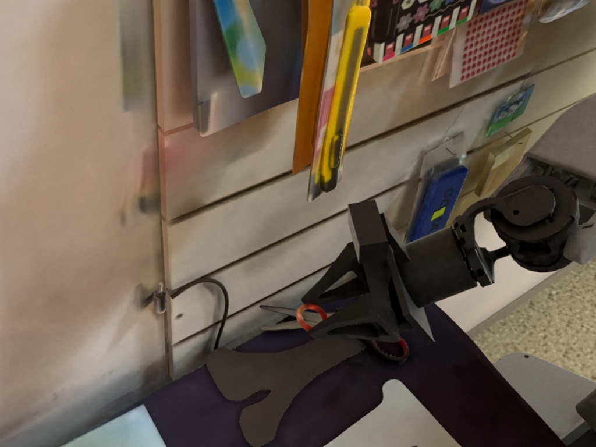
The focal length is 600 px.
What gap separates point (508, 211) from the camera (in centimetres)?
47.9

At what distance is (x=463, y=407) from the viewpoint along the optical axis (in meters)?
0.67

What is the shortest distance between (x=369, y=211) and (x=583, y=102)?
23.8 centimetres

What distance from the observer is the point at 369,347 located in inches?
27.14

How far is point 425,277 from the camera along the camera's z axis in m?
0.50

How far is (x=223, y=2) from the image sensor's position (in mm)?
319

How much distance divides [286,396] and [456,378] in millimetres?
200

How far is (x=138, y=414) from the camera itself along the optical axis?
60.6cm

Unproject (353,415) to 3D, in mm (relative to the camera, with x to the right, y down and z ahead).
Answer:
(59, 205, 641)

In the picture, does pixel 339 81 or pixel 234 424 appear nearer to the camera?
pixel 339 81

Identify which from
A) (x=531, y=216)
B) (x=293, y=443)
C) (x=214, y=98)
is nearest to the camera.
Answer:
(x=214, y=98)

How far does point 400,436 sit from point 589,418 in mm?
273

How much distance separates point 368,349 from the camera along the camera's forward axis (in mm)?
696

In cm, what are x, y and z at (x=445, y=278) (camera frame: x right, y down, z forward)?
(12.3, 4.6, 50.1)

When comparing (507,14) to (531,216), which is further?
(507,14)

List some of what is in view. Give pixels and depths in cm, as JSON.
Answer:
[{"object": "green blue pack", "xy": [500, 121], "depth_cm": 73.1}, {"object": "red plastic ring", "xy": [318, 308], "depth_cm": 57.6}, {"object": "blue eraser pack", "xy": [439, 202], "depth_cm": 71.2}]

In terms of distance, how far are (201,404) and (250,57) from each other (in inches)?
15.95

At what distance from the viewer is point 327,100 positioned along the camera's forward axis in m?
0.35
